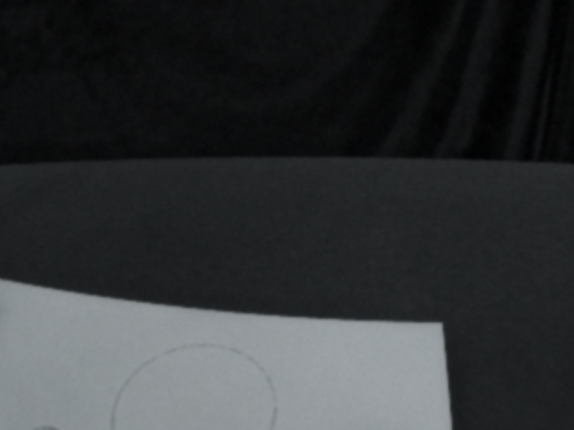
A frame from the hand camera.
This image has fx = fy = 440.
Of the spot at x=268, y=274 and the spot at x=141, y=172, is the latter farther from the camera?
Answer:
Yes.
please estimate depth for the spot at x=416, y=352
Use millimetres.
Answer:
About 153 mm.
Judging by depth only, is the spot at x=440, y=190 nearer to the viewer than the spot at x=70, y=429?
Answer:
No.
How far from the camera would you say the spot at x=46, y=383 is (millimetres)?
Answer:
About 155 mm.
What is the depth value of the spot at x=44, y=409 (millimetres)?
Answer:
About 144 mm.
